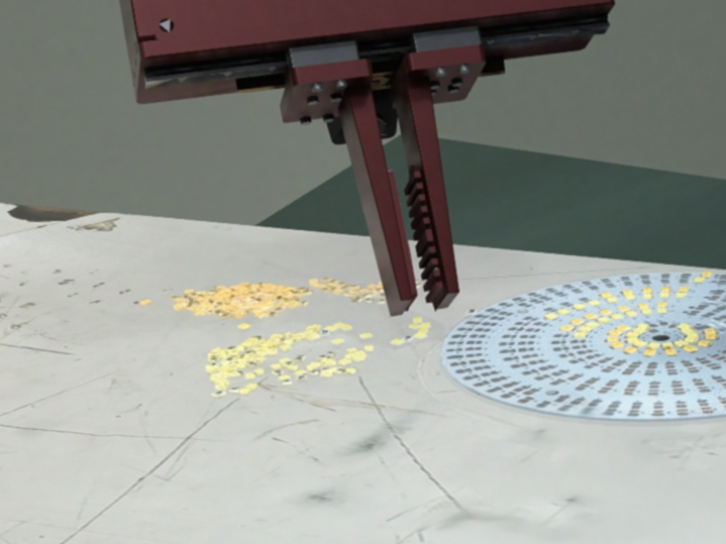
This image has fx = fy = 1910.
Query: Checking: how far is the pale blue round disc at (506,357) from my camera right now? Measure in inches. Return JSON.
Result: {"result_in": 23.5}
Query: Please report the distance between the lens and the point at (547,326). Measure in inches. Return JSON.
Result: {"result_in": 24.5}
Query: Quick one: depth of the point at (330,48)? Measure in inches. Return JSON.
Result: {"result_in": 24.7}
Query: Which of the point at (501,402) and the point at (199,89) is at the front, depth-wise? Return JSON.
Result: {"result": "point at (501,402)"}
